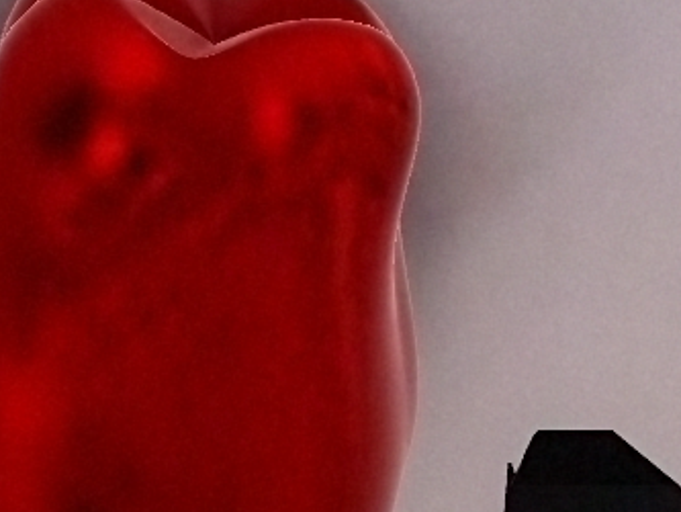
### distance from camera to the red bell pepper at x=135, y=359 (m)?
0.112 m.

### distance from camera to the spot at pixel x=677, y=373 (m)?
0.169 m.

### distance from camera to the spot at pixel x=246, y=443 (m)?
0.113 m.

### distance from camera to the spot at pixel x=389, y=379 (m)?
0.127 m.

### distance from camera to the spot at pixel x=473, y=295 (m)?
0.161 m.

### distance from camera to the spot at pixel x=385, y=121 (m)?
0.113 m.

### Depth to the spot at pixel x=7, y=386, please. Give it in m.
0.115 m.

